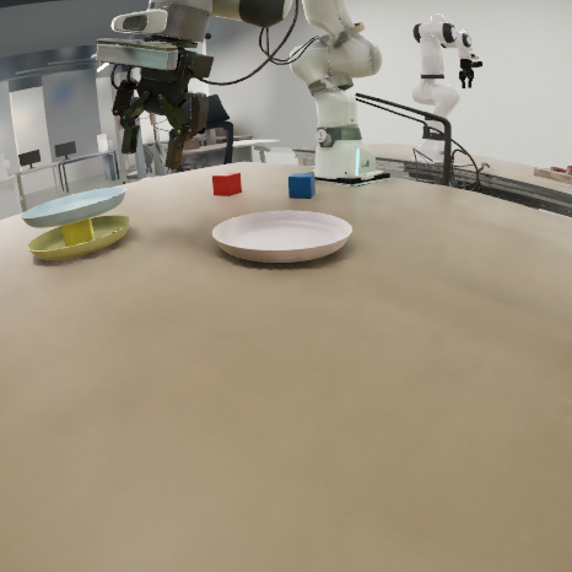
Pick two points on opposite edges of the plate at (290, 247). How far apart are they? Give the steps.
Real span ≈ 18.2 cm
Edge pixels: (212, 236), (349, 236)
Apparent span = 349 − 212 = 137 px
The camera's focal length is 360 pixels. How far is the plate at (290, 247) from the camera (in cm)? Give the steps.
Depth = focal length × real span ÷ apparent span = 360 × 18.2 ÷ 137 = 47.8 cm
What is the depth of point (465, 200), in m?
0.73
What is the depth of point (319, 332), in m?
0.29
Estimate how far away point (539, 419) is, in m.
0.18
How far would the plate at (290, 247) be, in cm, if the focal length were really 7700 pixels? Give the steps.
Depth = focal length × real span ÷ apparent span = 7700 × 18.2 ÷ 137 = 1022.9 cm
